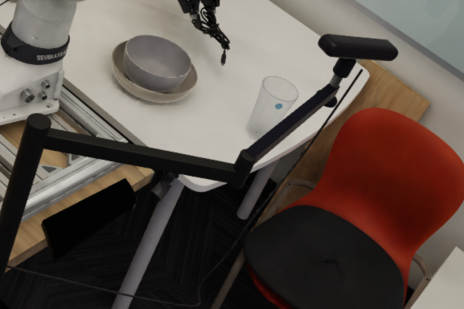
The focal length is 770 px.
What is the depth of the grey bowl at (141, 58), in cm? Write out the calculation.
Real size: about 15.8 cm
Edges: (124, 51), (186, 76)
Size in pixels = sqrt((186 - 124)^2 + (76 - 51)^2) = 67 px
Depth = focal length * real size / size in pixels = 770 * 15.8 / 67 = 181.6 cm
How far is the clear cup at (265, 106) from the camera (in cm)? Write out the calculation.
Real size: about 7.8 cm
Edges: (254, 103), (285, 114)
Size in pixels = sqrt((285 - 254)^2 + (114 - 103)^2) = 33 px
Depth = focal length * real size / size in pixels = 770 * 7.8 / 33 = 182.0 cm
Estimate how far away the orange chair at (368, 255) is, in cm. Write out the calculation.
Real size: about 49.6 cm
Edges: (281, 190), (421, 294)
Size in pixels = sqrt((421 - 281)^2 + (294 - 190)^2) = 174 px
Depth = focal length * real size / size in pixels = 770 * 49.6 / 174 = 219.5 cm
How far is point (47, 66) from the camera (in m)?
1.514
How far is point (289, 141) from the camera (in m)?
1.954
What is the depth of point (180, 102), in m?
1.907
